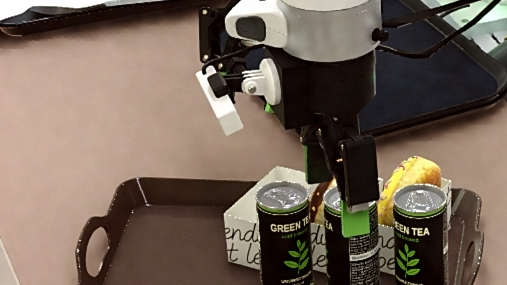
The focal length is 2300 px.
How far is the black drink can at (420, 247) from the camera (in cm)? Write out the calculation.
True span ≈ 5.2 cm
Edges: (394, 248), (447, 247)
Span in pixels = sqrt((447 - 394)^2 + (248 - 247)^2) = 53 px
Distance from the camera = focal length * true span / span in pixels = 2300 * 5.2 / 53 = 225.7 cm
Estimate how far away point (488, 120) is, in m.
2.60
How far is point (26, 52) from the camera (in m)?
2.79
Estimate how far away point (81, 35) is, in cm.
282.0
